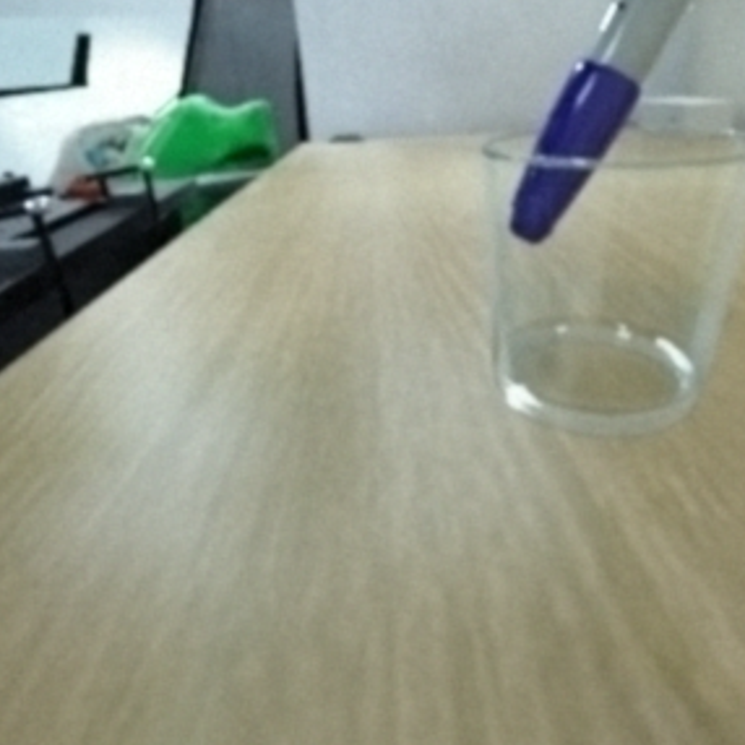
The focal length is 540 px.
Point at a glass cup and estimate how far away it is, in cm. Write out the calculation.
Location: (634, 300)
Edge pixels: (489, 282), (731, 282)
Size in the image = 731 - 489 = 242 px
True size ~ 6.9 cm
Depth = focal length * true size / size in the image = 540 * 6.9 / 242 = 15.4 cm
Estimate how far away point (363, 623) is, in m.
0.117
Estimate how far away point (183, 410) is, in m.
0.198
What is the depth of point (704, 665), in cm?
10.6
